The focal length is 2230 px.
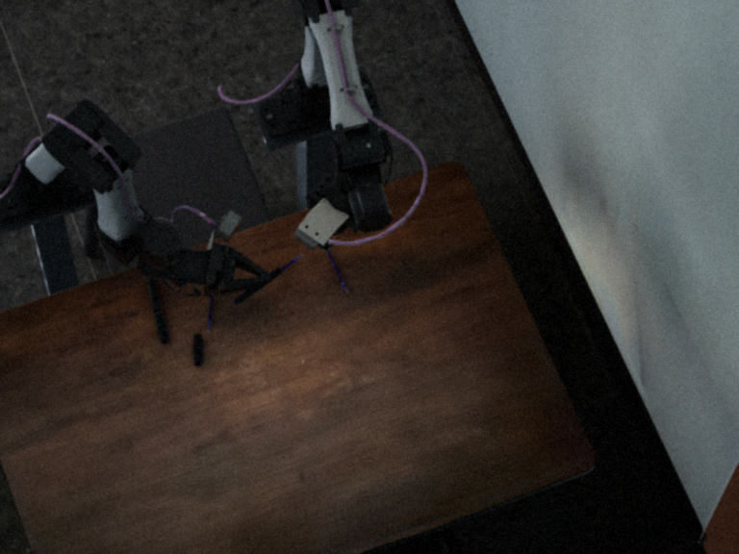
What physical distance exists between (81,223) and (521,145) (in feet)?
3.06

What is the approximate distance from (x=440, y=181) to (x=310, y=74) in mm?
327

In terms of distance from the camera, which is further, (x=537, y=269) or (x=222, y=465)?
(x=537, y=269)

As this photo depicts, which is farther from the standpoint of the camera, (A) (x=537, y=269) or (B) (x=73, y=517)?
(A) (x=537, y=269)

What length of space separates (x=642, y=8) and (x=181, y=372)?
38.25 inches

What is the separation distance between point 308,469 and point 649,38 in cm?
90.8

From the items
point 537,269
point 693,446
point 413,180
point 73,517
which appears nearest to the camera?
point 73,517

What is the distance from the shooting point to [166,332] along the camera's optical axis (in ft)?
12.19

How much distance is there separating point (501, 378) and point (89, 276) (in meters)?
1.20

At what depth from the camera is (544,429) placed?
3.66 meters

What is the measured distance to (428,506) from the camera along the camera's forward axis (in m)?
3.60

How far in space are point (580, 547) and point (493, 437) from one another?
77.8 cm

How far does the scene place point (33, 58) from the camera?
4.80m

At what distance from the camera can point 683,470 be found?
4.32 meters

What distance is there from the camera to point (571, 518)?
4380 mm

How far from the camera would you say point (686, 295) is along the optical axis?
395.0cm

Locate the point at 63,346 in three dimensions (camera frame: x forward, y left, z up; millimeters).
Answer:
(3705, 510, -116)

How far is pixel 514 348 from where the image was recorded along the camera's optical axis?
12.214ft

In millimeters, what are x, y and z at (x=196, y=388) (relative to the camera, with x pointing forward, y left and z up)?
(3679, 285, -184)

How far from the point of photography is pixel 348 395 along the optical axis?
3.68m

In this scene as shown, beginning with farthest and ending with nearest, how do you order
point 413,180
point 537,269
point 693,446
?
point 537,269 > point 693,446 > point 413,180

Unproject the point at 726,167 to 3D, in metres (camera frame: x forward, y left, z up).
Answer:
(3.544, -0.567, 0.174)

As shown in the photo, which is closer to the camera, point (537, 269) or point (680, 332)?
point (680, 332)
